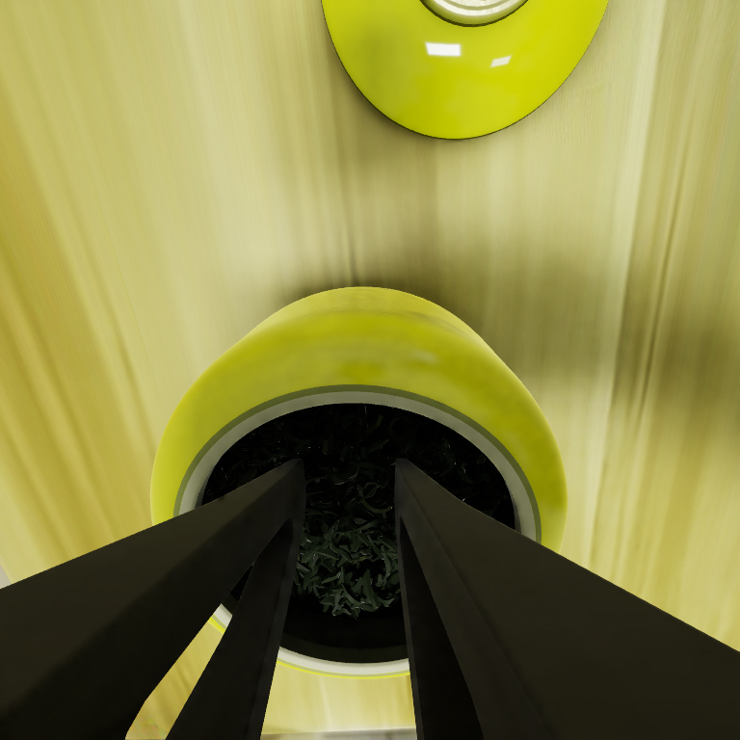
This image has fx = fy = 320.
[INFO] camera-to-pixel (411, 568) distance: 6.7 centimetres
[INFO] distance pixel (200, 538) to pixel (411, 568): 4.6 centimetres
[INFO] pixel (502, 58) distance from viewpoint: 10.6 centimetres
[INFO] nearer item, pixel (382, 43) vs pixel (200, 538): pixel (200, 538)
